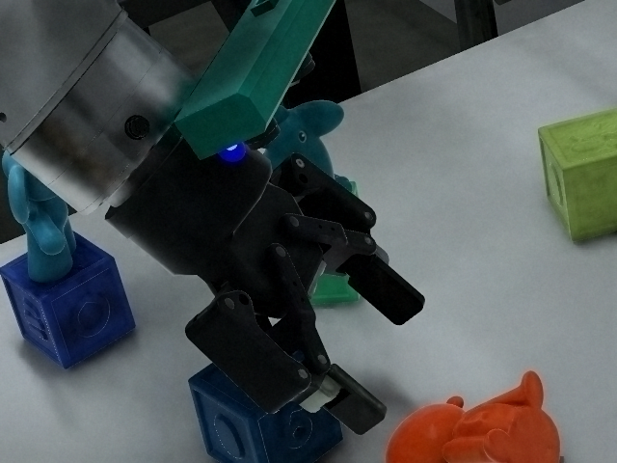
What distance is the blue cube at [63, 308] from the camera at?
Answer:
976 millimeters
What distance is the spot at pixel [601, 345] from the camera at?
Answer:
913 millimeters
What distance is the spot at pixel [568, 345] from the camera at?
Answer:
919 millimeters
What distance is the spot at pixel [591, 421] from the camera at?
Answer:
863 millimeters
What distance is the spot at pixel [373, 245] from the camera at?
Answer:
857 millimeters
